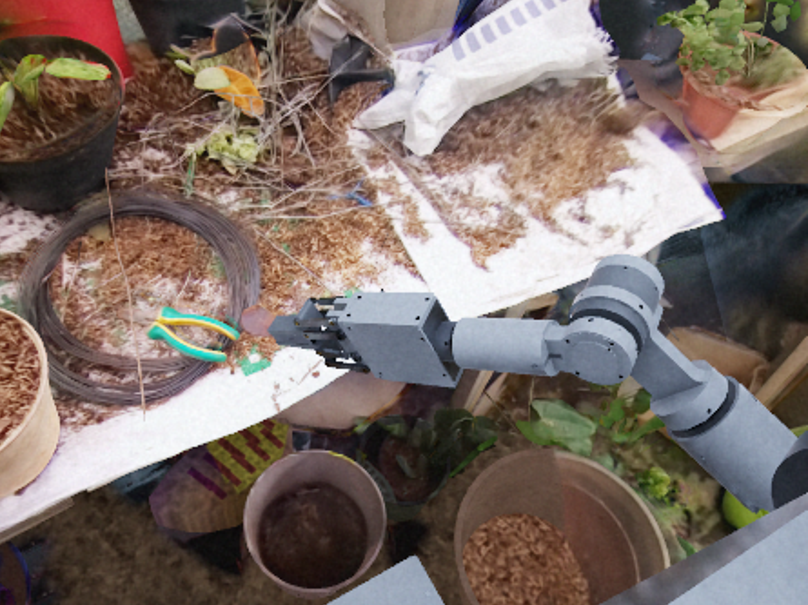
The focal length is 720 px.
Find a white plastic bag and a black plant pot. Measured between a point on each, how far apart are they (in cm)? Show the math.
White plastic bag: pixel (534, 40), depth ≈ 110.4 cm
Black plant pot: pixel (22, 135), depth ≈ 91.8 cm
Offset in the image plane ≈ 72.6 cm
Depth offset = 110.4 - 91.8 = 18.6 cm
Total distance = sqrt(offset in the image plane^2 + depth offset^2) = sqrt(72.6^2 + 18.6^2) = 74.9 cm
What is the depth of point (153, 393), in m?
0.864
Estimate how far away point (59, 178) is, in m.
0.946
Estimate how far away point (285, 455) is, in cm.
148.6
